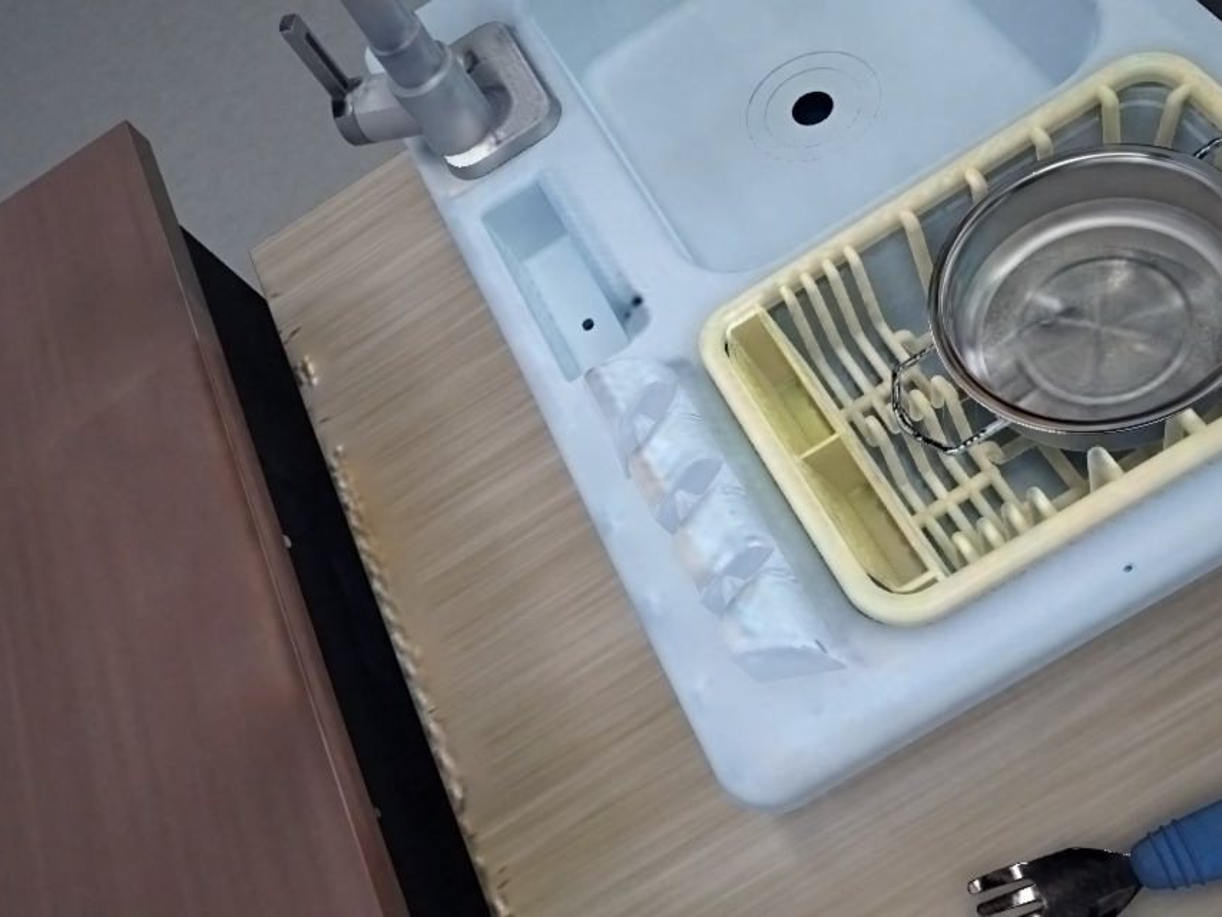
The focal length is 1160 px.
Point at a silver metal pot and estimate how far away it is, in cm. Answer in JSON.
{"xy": [1027, 313], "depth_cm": 39.3}
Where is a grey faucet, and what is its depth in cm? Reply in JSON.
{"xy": [388, 98], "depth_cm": 45.5}
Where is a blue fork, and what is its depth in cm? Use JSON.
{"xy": [1075, 883], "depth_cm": 36.8}
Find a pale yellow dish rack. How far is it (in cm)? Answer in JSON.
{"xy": [768, 401], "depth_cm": 38.6}
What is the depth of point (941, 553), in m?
0.400
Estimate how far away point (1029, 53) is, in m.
0.471
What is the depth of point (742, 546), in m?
0.347
